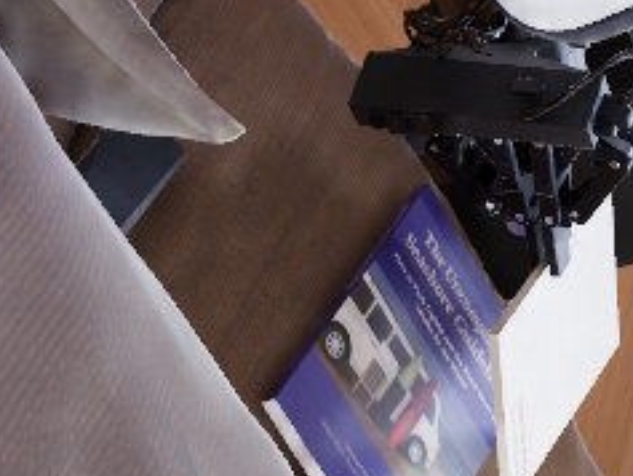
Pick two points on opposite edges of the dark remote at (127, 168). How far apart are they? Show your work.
Actual size ≈ 4.5 cm
Endpoints: (93, 142), (157, 192)
Apparent size = sqrt((157 - 93)^2 + (192 - 142)^2) = 81 px
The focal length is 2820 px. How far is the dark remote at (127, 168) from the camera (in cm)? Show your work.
Depth = focal length * actual size / apparent size = 2820 * 4.5 / 81 = 156.7 cm
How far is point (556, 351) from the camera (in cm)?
171.1
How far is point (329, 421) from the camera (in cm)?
166.3
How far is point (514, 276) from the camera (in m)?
1.931
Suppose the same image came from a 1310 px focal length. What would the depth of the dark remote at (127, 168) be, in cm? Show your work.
Depth = focal length * actual size / apparent size = 1310 * 4.5 / 81 = 72.8 cm
